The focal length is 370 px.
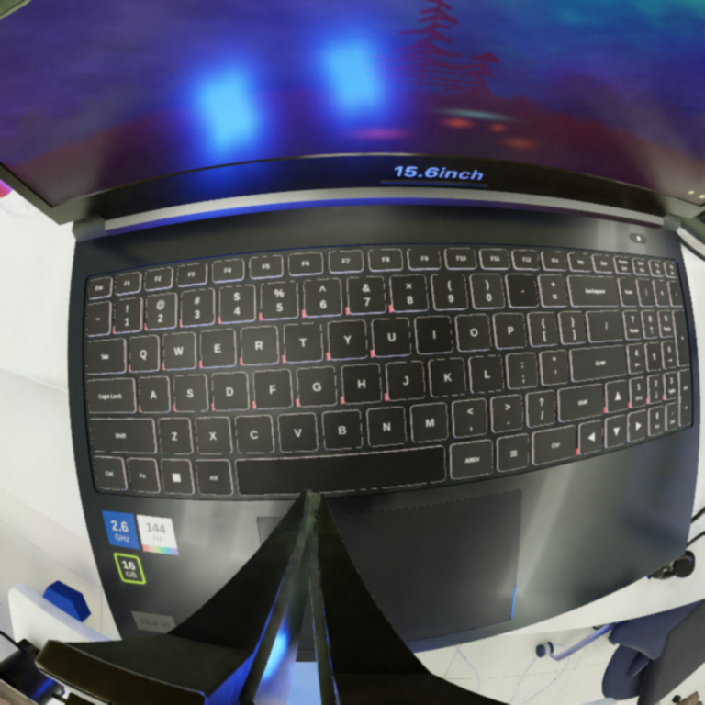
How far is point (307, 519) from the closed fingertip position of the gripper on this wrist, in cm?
1.5

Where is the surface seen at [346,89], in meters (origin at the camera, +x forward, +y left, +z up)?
(0.091, 0.002, 0.080)

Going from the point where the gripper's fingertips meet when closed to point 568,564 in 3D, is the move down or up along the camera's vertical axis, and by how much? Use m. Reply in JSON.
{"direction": "down", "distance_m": 0.065}

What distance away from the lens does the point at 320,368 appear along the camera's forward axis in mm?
146

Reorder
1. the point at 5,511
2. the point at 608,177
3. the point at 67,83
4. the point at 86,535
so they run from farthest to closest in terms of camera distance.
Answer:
the point at 5,511, the point at 86,535, the point at 608,177, the point at 67,83

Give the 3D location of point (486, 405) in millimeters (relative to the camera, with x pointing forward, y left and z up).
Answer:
(150, -58, -23)

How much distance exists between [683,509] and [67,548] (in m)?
1.501

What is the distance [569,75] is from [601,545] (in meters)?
0.214

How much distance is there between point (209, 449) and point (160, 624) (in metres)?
0.107

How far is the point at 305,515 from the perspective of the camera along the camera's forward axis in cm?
8.7

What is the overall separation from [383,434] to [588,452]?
10.5 centimetres

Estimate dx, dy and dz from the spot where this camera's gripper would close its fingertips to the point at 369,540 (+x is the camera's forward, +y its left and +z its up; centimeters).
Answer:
(4.1, -1.8, -3.5)

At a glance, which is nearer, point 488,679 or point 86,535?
point 86,535

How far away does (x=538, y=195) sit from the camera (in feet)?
0.490

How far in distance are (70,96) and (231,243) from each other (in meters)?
0.093

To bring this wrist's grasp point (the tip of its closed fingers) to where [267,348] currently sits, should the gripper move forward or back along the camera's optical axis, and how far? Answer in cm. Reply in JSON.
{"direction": "forward", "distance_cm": 4.4}

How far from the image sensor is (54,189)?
0.107 meters

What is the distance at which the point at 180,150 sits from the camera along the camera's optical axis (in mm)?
108

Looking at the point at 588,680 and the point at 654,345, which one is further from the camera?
the point at 588,680

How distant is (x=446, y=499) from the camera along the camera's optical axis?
14.5cm

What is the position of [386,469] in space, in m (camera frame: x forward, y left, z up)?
(0.144, -0.014, -0.048)

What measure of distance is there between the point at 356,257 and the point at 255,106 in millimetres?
74

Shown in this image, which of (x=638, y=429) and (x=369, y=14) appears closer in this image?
(x=369, y=14)

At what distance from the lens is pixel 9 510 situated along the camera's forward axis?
0.854 m

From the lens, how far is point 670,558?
14.8 centimetres

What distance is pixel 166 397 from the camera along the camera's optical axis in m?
0.142

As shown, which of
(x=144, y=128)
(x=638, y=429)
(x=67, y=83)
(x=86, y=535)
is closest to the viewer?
(x=67, y=83)
